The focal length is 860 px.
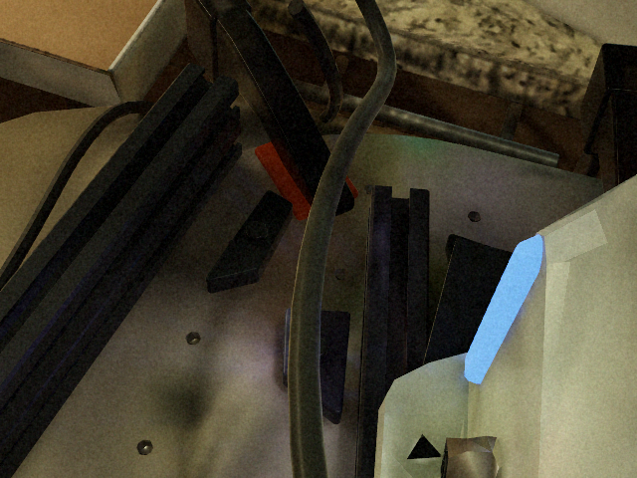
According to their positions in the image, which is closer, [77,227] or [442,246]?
[77,227]

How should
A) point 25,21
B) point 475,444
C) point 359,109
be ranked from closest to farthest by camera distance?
point 475,444
point 359,109
point 25,21

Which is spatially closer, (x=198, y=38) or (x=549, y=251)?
(x=549, y=251)

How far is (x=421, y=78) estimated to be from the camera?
623 millimetres

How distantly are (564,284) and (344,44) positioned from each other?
42.3 centimetres

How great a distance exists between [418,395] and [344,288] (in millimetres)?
75

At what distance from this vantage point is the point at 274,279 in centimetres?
30.3

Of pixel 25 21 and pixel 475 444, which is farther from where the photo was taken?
pixel 25 21

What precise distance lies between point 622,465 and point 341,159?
9.0cm

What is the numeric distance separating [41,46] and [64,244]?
0.297 metres

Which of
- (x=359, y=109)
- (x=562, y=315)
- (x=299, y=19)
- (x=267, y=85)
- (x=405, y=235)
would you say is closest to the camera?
(x=562, y=315)

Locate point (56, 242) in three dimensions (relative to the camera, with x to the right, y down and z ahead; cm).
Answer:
(-7.8, 0.1, 25.8)

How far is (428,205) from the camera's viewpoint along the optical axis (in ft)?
0.972

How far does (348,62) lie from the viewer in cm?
63.5

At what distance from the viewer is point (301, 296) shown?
0.519 feet

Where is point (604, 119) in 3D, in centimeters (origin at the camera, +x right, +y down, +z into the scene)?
(10.7, -4.5, 32.4)

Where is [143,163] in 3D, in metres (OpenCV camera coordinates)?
(-0.057, -0.025, 0.284)

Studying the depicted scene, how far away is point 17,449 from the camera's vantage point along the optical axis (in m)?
0.255

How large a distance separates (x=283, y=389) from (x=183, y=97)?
104mm

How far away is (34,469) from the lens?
0.262m

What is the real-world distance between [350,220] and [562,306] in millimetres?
163

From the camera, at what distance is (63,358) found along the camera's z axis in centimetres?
25.9

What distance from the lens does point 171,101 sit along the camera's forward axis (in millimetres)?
292
